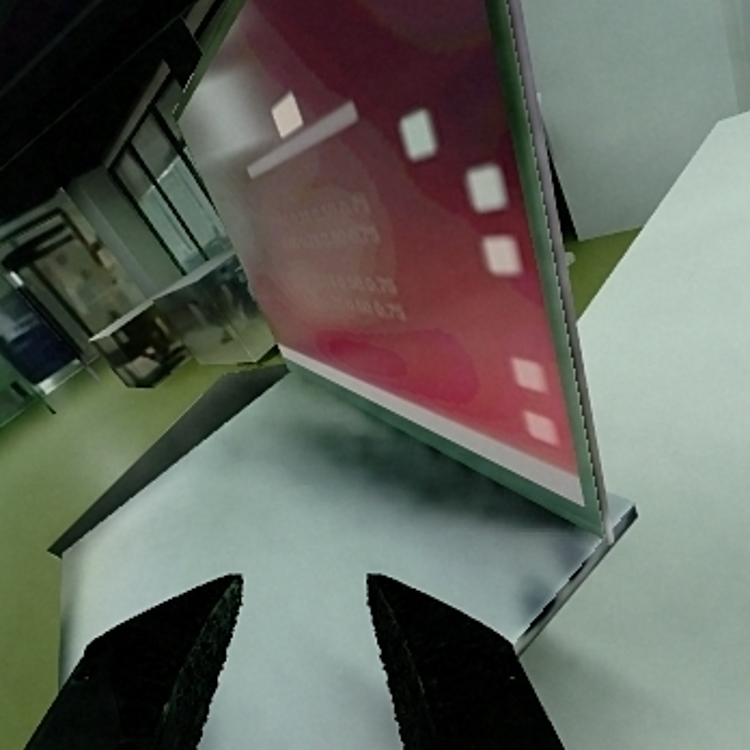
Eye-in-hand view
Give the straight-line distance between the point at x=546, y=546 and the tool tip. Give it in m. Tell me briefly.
Approximately 0.11 meters.
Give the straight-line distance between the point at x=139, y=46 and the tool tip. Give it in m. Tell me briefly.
Approximately 0.35 meters.
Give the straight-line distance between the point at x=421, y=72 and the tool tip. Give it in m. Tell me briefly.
Approximately 0.17 meters.
